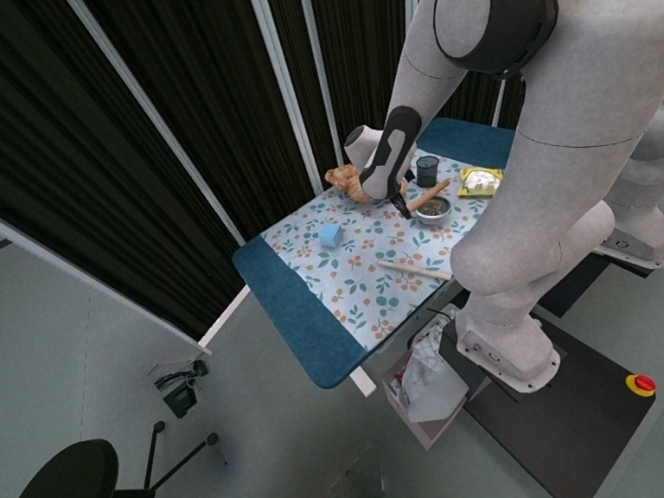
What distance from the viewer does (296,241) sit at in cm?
106.7

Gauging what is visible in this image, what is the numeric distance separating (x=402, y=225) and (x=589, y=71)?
30.28 inches

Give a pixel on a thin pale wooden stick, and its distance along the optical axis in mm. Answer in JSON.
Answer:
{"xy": [420, 271], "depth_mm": 812}

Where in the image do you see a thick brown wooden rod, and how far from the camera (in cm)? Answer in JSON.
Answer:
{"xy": [437, 188], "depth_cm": 95.3}

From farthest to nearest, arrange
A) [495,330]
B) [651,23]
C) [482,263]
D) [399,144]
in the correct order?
[495,330]
[399,144]
[482,263]
[651,23]

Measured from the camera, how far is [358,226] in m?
1.04

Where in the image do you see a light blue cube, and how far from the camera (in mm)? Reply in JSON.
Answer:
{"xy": [330, 239], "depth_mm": 957}

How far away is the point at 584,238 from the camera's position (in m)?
0.37

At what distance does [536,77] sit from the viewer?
259mm

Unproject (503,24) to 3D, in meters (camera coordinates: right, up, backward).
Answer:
(0.150, 0.196, -0.222)

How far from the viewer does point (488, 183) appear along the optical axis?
0.96 metres

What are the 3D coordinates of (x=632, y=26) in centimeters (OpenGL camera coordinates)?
(23.6, 17.5, -20.0)

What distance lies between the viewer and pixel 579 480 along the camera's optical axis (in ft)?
2.71

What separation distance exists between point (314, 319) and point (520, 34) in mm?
747

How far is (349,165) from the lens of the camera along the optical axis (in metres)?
1.15

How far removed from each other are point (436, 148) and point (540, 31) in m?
1.17

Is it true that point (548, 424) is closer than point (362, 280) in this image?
No

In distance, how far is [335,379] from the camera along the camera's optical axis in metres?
0.67

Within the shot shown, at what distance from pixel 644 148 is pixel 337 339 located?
804 mm

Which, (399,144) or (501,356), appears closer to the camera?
(399,144)
